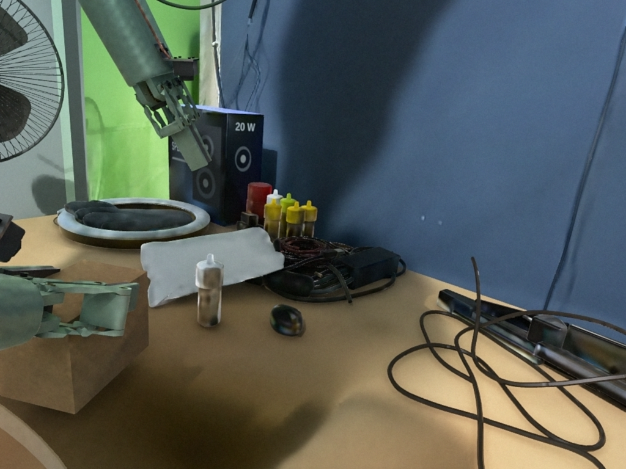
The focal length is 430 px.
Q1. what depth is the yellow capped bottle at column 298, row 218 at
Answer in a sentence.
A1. In camera coordinates, the yellow capped bottle at column 298, row 218 has a depth of 730 millimeters.

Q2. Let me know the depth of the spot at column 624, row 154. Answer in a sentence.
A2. The spot at column 624, row 154 lies at roughly 570 millimeters from the camera.

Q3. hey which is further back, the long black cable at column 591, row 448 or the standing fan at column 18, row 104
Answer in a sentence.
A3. Of the long black cable at column 591, row 448 and the standing fan at column 18, row 104, the one with the larger depth is the standing fan.

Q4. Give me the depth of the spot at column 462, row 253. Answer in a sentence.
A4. The estimated depth of the spot at column 462, row 253 from the camera is 733 millimeters.

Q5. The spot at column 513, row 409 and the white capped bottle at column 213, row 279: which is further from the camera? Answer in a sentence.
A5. From the camera's viewpoint, the farther of the spot at column 513, row 409 and the white capped bottle at column 213, row 279 is the white capped bottle at column 213, row 279.

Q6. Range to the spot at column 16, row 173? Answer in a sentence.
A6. From the viewpoint of this photo, the spot at column 16, row 173 is 1561 millimeters away.

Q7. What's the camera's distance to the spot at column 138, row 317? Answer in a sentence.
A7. The spot at column 138, row 317 lies at roughly 390 millimeters from the camera.

